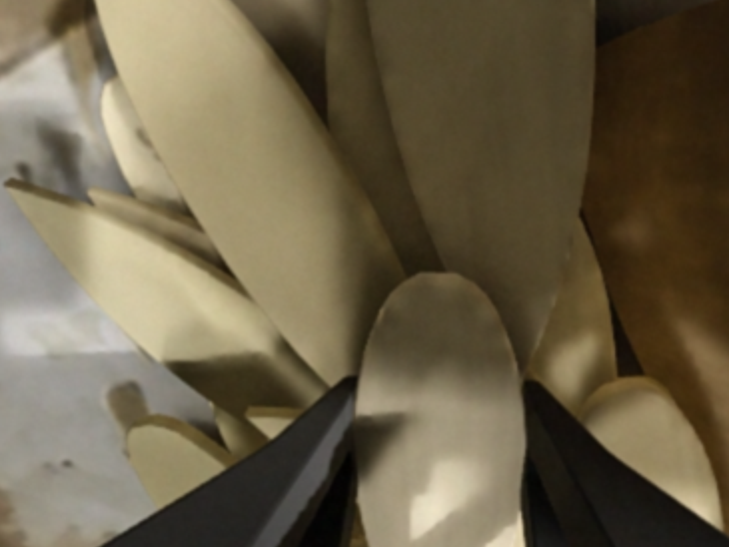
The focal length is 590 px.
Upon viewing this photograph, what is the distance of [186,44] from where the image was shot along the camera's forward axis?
10.3 centimetres

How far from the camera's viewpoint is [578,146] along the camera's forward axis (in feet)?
0.285

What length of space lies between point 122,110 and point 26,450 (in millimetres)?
113

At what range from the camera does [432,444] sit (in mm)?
103

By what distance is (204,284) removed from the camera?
0.433ft

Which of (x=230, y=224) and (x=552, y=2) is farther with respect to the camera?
(x=230, y=224)

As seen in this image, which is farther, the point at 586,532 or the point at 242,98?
the point at 242,98

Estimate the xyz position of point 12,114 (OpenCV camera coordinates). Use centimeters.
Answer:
(-6.9, -3.1, 13.3)

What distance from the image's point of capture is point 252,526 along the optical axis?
0.061m

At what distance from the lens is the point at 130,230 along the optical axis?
12.9 centimetres

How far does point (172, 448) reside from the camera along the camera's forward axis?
0.130 metres

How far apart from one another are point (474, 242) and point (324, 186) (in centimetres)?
2.7

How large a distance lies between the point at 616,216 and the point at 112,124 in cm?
9.9

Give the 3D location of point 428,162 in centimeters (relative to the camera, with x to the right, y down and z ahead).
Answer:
(1.1, -1.7, 9.5)

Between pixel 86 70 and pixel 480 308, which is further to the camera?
pixel 86 70

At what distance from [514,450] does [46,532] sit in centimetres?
17.1

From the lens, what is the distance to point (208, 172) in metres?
0.110
